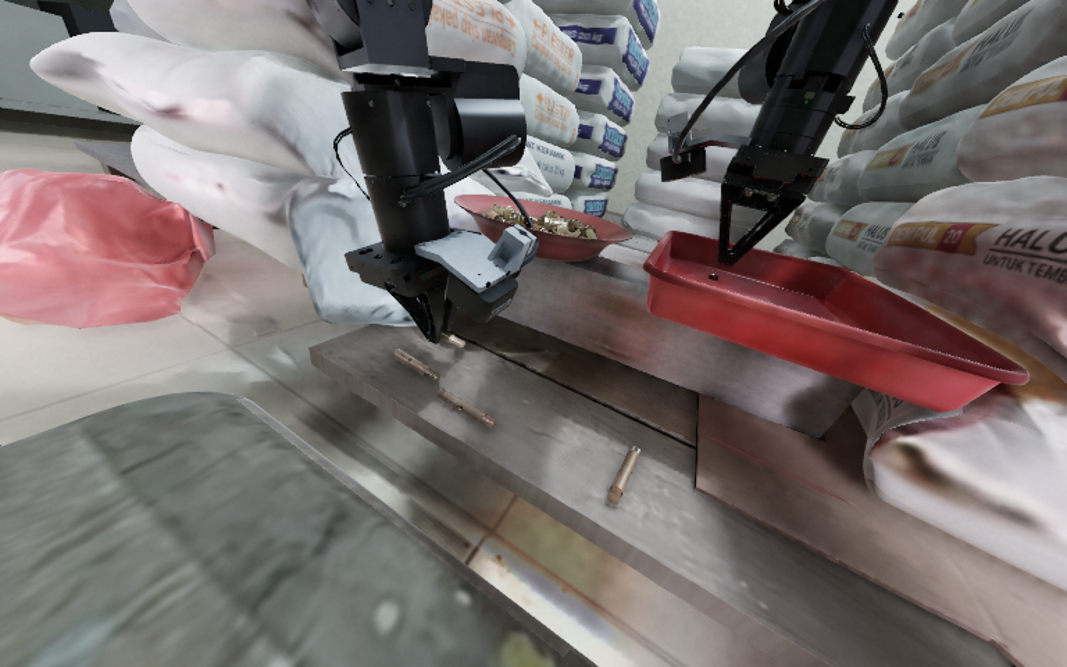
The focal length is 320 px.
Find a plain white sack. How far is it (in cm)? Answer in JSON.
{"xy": [271, 122], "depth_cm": 34.9}
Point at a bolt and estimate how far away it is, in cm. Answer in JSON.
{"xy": [617, 491], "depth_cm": 22.9}
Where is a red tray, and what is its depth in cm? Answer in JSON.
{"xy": [913, 339], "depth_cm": 28.2}
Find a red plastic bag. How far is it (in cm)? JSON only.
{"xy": [59, 274], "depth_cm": 37.3}
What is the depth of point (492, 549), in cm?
26.1
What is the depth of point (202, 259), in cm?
53.7
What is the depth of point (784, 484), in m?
0.271
